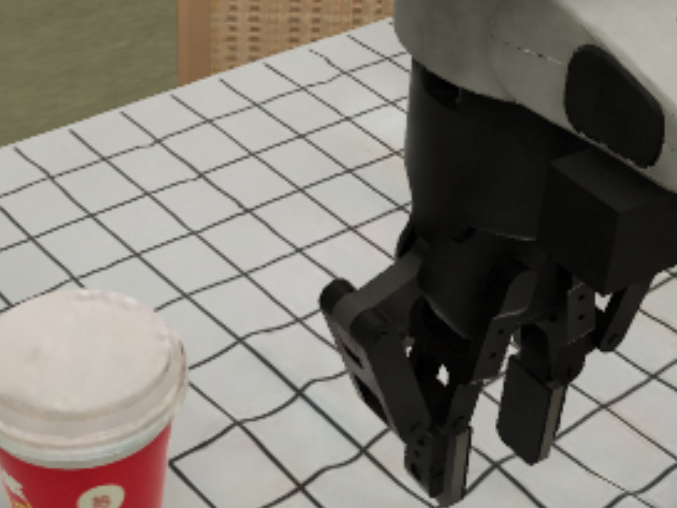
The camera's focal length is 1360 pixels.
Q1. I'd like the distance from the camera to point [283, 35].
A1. 1344 mm

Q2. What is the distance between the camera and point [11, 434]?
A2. 485 mm

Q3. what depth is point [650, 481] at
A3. 620 mm

